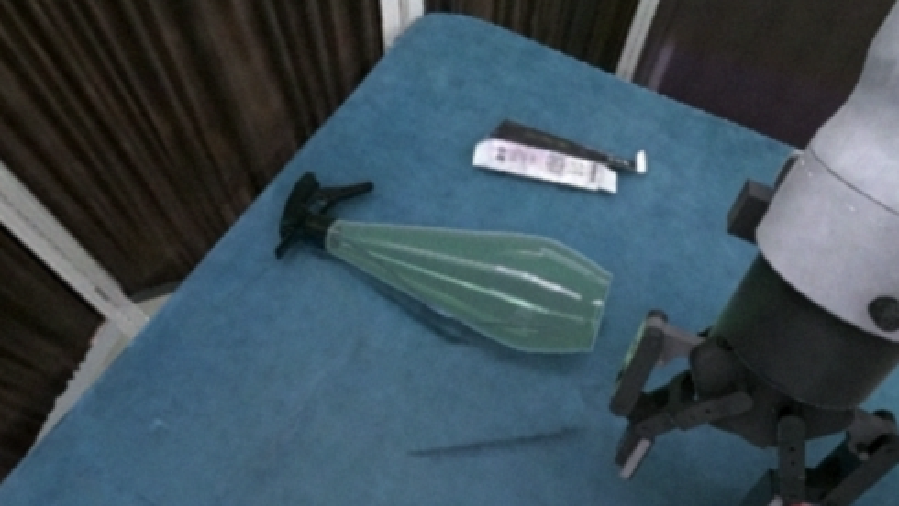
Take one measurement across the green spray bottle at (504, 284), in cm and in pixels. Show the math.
True size ≈ 23.4 cm
Opposite edges: (330, 226), (601, 316)
Size in the image = √((601 - 330)² + (316 - 226)²) = 286 px
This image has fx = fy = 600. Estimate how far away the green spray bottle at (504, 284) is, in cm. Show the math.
Depth = focal length · true size / size in the image = 600 · 23.4 / 286 = 49.1 cm
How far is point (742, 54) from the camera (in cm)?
107.4
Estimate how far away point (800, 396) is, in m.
0.263
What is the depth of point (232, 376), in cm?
46.3
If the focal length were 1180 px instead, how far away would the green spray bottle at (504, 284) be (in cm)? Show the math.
Depth = focal length · true size / size in the image = 1180 · 23.4 / 286 = 96.5 cm
